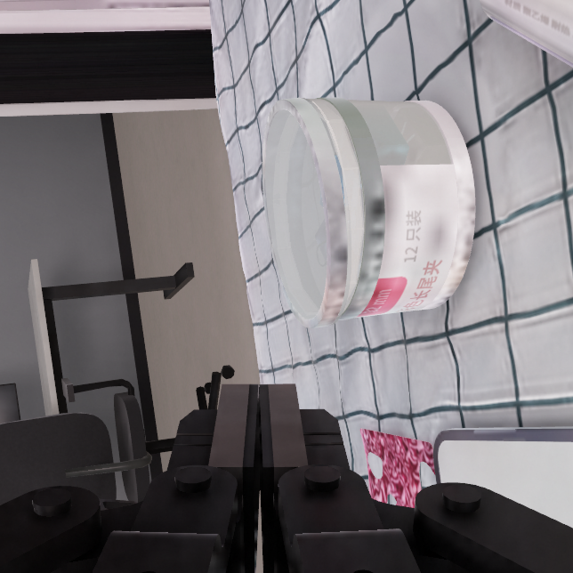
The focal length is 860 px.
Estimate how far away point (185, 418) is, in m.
0.152
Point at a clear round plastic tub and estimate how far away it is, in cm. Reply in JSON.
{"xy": [421, 254], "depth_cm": 36.6}
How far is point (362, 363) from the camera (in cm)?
50.2
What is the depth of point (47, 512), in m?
0.110
